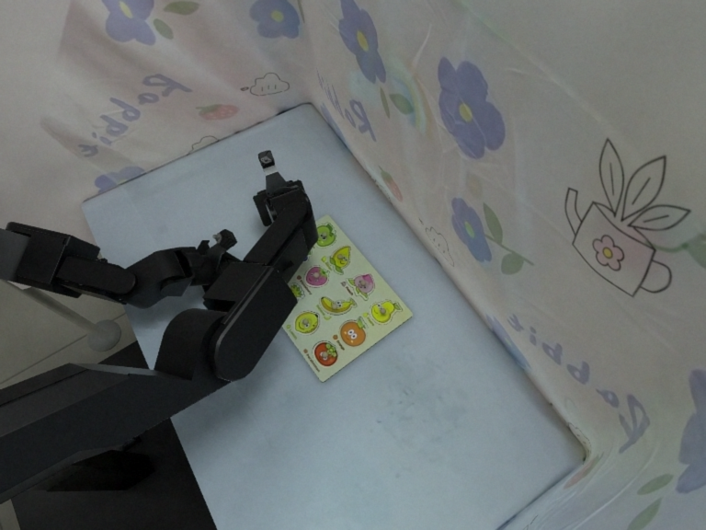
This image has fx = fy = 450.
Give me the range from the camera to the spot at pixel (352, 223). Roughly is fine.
99cm
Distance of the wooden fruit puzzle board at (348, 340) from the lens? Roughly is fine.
87cm
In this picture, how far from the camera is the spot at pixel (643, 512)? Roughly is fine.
40cm
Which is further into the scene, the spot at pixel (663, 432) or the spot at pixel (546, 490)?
The spot at pixel (546, 490)
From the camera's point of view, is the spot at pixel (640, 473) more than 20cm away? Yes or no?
Yes
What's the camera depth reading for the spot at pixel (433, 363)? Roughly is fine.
85cm
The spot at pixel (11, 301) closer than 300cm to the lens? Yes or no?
Yes
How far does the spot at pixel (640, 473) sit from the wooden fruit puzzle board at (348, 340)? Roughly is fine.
51cm
